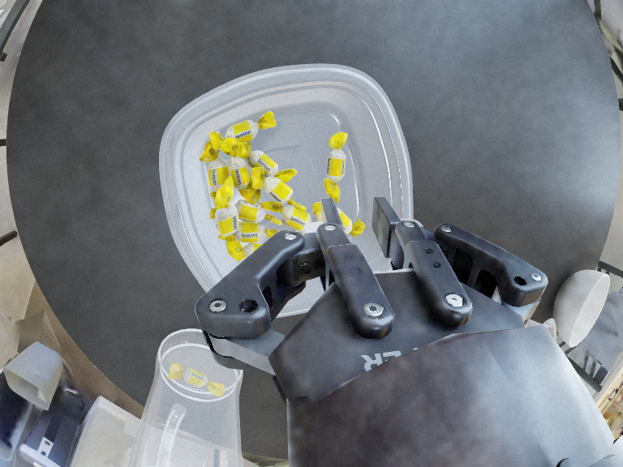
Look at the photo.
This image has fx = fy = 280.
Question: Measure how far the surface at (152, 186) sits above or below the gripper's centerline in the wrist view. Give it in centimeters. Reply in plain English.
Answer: It's 0.4 centimeters up.

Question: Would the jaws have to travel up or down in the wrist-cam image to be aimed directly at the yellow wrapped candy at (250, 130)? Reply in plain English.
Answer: The gripper should go up.

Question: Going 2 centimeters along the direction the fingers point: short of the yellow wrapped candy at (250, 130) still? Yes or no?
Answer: yes

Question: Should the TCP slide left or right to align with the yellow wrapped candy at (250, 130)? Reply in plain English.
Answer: The answer is left.

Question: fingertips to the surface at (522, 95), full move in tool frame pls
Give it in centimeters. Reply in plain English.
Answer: Shift 24.8 centimeters to the right, 10.0 centimeters up and 14.1 centimeters forward.

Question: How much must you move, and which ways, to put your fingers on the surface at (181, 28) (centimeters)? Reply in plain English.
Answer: 12.9 centimeters to the left, 13.6 centimeters up and 8.6 centimeters forward to reach the surface at (181, 28).

